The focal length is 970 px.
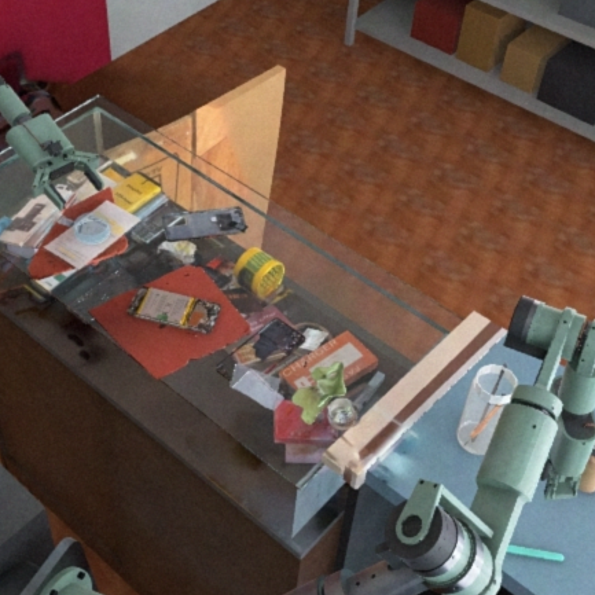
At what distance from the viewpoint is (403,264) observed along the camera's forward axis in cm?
331.1

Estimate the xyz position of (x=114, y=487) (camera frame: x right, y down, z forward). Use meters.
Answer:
(-0.407, 0.422, 2.135)

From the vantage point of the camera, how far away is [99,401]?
1911 mm

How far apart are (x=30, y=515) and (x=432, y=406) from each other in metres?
0.689

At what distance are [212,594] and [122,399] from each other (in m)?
0.533

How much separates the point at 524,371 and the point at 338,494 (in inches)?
15.03

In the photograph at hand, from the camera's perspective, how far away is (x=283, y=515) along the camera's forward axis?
5.537ft

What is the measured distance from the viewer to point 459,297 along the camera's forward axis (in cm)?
322.7

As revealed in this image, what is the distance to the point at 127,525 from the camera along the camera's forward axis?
2225mm

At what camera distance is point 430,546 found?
976 millimetres

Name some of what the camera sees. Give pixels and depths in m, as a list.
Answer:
- white lcd screen packet (73, 250): 1.812 m
- red work mat (161, 342): 1.700 m

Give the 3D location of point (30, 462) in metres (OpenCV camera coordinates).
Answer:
(-0.707, 0.440, 2.529)

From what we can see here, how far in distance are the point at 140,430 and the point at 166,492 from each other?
0.165 meters

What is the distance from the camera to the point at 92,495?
7.620 ft

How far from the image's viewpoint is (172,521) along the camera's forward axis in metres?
2.007
